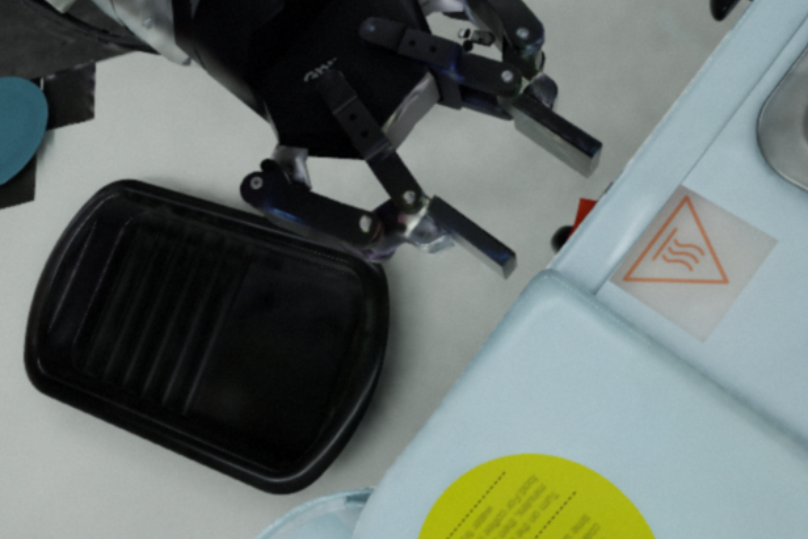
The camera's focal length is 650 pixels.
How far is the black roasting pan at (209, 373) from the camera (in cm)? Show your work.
Physical span: about 15.4 cm
Opposite edges: (161, 447), (255, 214)
Span in the image = sqrt((255 - 161)^2 + (447 - 214)^2) = 251 px
Distance from the camera = focal length * physical span / span in the image = 650 * 15.4 / 251 = 39.9 cm
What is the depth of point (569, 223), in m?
0.40
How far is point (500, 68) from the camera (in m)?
0.25
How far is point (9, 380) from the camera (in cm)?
47.0
